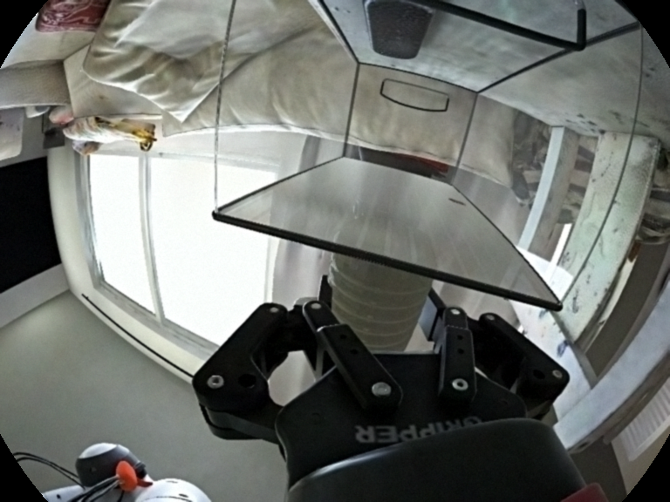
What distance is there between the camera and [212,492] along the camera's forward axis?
35.21 inches

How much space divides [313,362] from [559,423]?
212 millimetres

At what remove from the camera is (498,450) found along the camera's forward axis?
0.028m

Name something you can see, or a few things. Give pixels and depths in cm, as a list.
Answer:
- clear holder [420,114]: 6.0 cm

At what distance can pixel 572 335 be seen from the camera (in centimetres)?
16.2

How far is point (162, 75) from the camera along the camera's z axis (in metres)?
0.381

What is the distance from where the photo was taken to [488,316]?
0.113 metres

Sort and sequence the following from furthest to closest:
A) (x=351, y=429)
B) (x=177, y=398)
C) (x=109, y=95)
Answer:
(x=177, y=398), (x=109, y=95), (x=351, y=429)

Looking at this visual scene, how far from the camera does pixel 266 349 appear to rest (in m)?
0.116

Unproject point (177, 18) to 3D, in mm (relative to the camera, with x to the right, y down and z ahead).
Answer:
(-247, -364, 242)

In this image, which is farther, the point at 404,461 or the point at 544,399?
the point at 544,399

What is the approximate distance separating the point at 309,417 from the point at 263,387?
0.053ft

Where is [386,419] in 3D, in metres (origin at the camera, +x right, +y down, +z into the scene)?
(0.015, 0.047, 0.062)

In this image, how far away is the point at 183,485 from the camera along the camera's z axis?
7.13 inches

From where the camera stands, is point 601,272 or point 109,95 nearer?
point 601,272

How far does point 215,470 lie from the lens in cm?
103.4

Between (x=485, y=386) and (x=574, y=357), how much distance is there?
174mm
